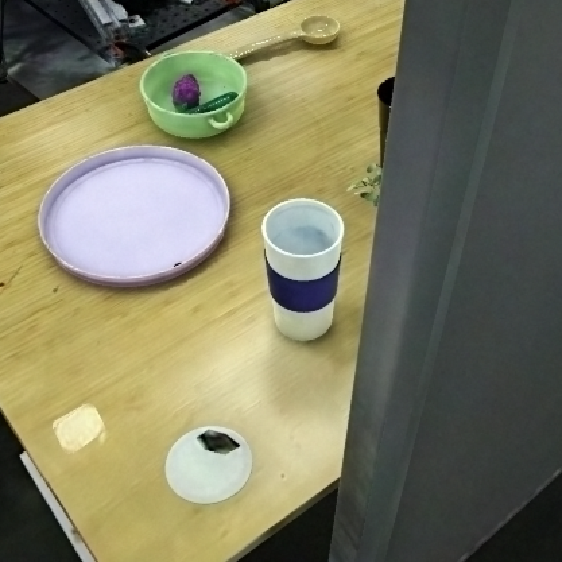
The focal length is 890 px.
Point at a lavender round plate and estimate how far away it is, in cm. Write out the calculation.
Location: (171, 206)
Edge pixels: (37, 216), (228, 216)
Apparent span = 228 − 37 = 191 px
Physical span ≈ 24.8 cm
Distance = focal length × physical span ÷ apparent span = 890 × 24.8 ÷ 191 = 115.6 cm
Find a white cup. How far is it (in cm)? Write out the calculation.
Location: (287, 239)
Edge pixels: (266, 269), (339, 269)
Apparent span = 339 − 266 = 73 px
Physical span ≈ 8.0 cm
Distance = focal length × physical span ÷ apparent span = 890 × 8.0 ÷ 73 = 97.5 cm
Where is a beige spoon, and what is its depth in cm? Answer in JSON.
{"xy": [324, 33], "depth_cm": 148.8}
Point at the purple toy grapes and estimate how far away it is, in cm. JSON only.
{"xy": [183, 90], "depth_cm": 130.4}
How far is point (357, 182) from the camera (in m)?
0.987
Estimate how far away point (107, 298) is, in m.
1.093
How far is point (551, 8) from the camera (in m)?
0.460
